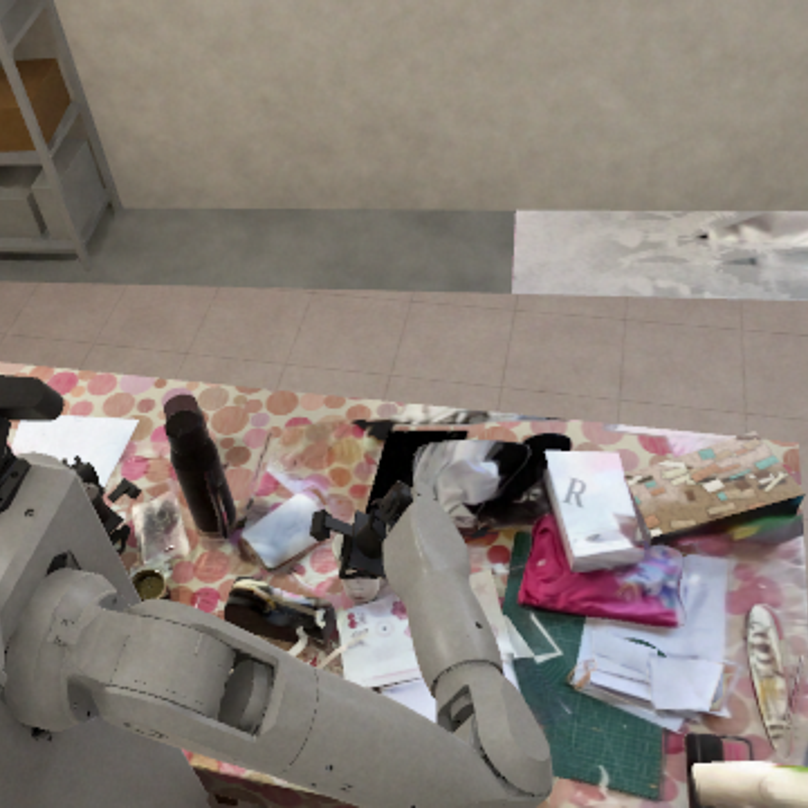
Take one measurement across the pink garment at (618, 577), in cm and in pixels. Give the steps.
Physical size ≈ 27.7 cm
Edges: (527, 559), (679, 590)
Size in pixels = √((679 - 527)² + (590 - 559)²) = 155 px
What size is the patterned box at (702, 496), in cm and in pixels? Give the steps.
Physical size ≈ 30.1 cm
Edges: (637, 516), (785, 471)
Size in pixels = √((785 - 637)² + (516 - 471)²) = 155 px
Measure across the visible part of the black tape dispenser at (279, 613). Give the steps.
Physical size ≈ 19.9 cm
Edges: (229, 598), (331, 629)
Size in pixels = √((331 - 229)² + (629 - 598)²) = 107 px
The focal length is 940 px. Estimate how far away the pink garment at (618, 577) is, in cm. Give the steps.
Depth = focal length × physical size / size in pixels = 940 × 27.7 / 155 = 168.0 cm
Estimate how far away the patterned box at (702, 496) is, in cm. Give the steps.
Depth = focal length × physical size / size in pixels = 940 × 30.1 / 155 = 182.5 cm
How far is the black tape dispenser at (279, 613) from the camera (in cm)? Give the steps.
Depth = focal length × physical size / size in pixels = 940 × 19.9 / 107 = 174.8 cm
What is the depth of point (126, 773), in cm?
115.5
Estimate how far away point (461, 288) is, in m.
3.515
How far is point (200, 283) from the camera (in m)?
3.714
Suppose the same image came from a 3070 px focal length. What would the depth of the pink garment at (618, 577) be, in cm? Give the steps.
Depth = focal length × physical size / size in pixels = 3070 × 27.7 / 155 = 548.6 cm
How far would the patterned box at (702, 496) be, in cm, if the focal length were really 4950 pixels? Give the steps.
Depth = focal length × physical size / size in pixels = 4950 × 30.1 / 155 = 961.3 cm
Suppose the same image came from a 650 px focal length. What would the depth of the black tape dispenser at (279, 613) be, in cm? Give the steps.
Depth = focal length × physical size / size in pixels = 650 × 19.9 / 107 = 120.9 cm
